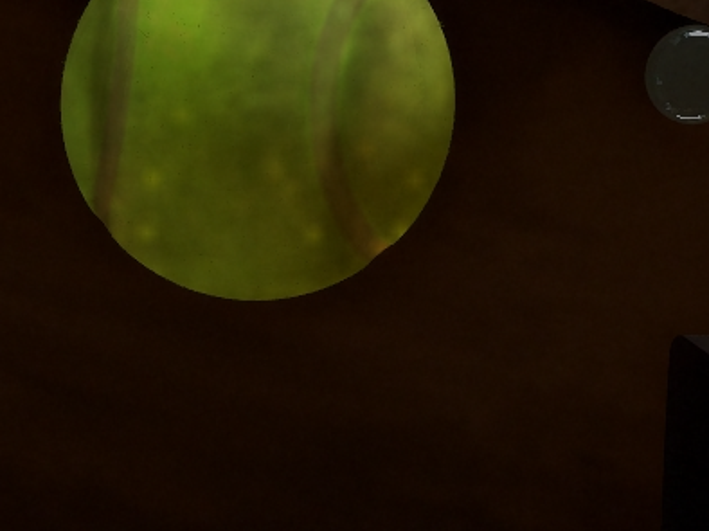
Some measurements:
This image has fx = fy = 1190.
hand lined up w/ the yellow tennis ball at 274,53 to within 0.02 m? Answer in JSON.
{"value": false}
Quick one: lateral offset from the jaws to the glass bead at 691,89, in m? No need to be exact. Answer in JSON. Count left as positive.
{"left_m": -0.09}
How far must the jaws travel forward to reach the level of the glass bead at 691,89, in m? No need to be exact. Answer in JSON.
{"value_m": 0.11}
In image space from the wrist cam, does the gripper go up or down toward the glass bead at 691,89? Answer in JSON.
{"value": "up"}
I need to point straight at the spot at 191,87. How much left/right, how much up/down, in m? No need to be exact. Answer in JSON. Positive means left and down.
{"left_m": 0.00, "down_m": -0.03}
